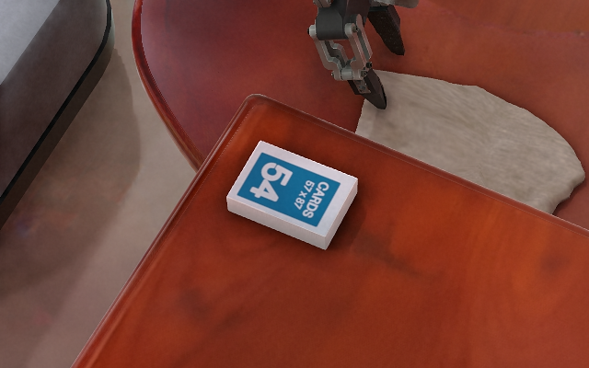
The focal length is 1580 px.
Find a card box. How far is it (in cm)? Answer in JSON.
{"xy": [324, 196], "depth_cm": 111.0}
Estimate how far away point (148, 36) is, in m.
1.387
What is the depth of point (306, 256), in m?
1.106
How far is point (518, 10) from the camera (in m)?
1.394
